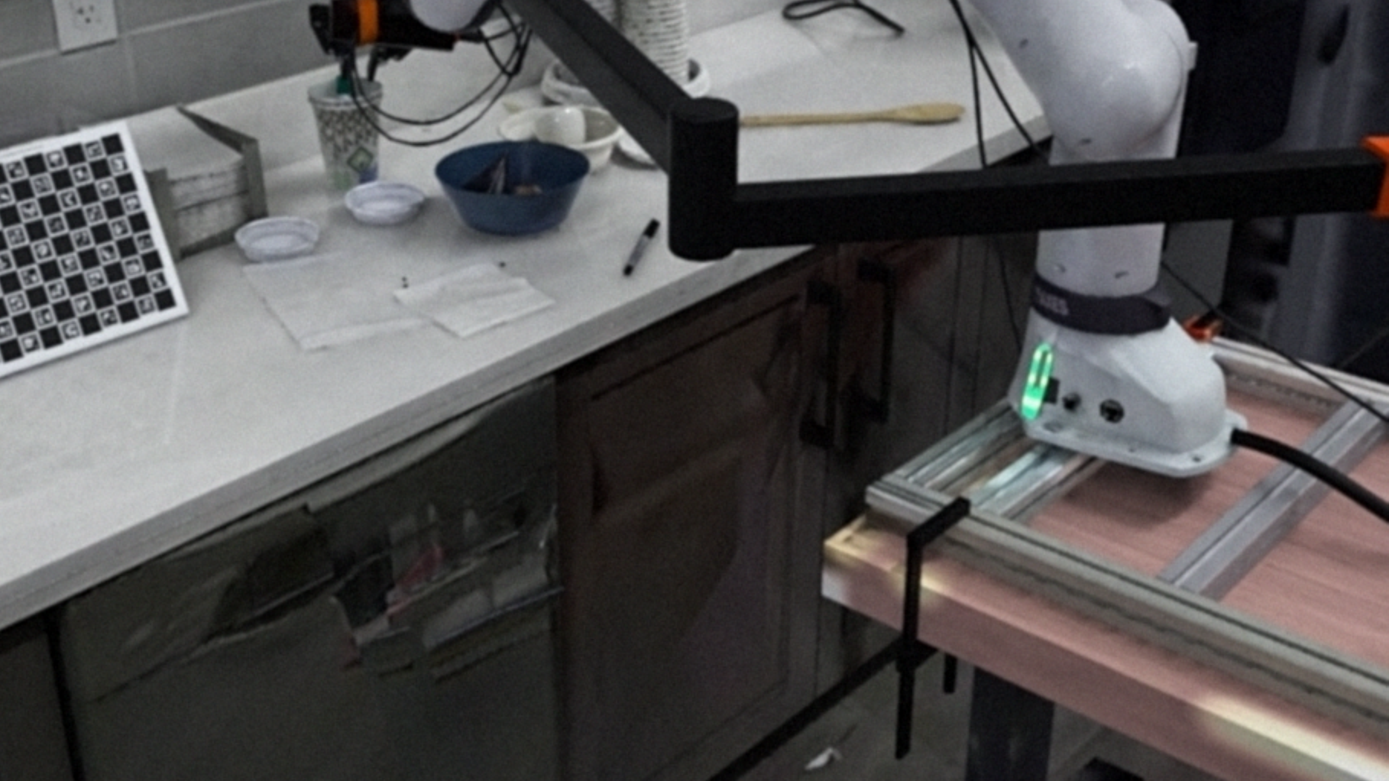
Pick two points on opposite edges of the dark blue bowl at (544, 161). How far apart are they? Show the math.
Actual size ≈ 15.4 cm
Edge pixels: (441, 188), (580, 188)
Apparent size = 580 - 441 = 139 px
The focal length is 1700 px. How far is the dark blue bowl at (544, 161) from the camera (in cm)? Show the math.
Distance from the camera = focal length * actual size / apparent size = 1700 * 15.4 / 139 = 188.3 cm
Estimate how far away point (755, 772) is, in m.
2.36
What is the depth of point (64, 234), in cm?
166.5
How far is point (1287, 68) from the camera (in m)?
2.79
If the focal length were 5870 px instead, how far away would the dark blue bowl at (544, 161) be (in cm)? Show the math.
Distance from the camera = focal length * actual size / apparent size = 5870 * 15.4 / 139 = 650.3 cm
